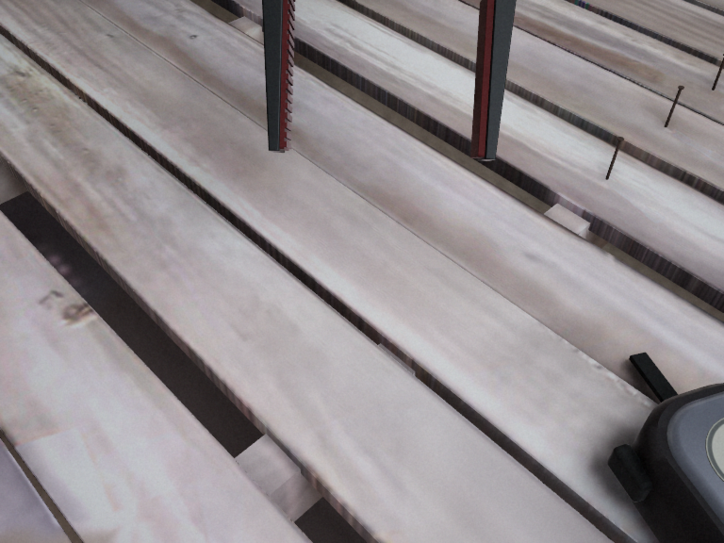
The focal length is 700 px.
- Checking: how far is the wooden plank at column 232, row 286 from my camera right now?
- approx. 39.4 centimeters
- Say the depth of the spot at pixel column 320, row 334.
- approx. 37.2 centimeters
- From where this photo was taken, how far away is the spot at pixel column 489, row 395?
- approx. 34.8 centimeters
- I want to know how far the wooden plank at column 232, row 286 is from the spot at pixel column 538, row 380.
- approx. 17.3 centimeters
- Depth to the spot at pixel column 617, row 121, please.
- approx. 50.3 centimeters
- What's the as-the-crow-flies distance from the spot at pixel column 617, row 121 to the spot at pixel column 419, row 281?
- approx. 21.5 centimeters
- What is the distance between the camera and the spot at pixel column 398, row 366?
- approx. 35.9 centimeters
